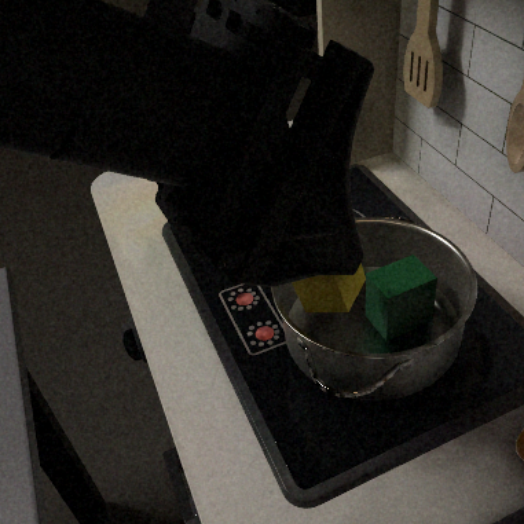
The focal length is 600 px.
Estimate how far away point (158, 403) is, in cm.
103.8
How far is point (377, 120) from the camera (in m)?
0.540
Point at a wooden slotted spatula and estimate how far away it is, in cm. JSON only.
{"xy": [421, 88], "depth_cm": 45.1}
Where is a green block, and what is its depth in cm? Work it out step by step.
Pixel: (402, 303)
Edges: (365, 312), (437, 280)
Size in the image = √((437 − 365)² + (312 − 280)²) = 79 px
True size ≈ 5.3 cm
Depth = focal length × true size ÷ size in the image = 600 × 5.3 ÷ 79 = 40.3 cm
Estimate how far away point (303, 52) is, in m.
0.207
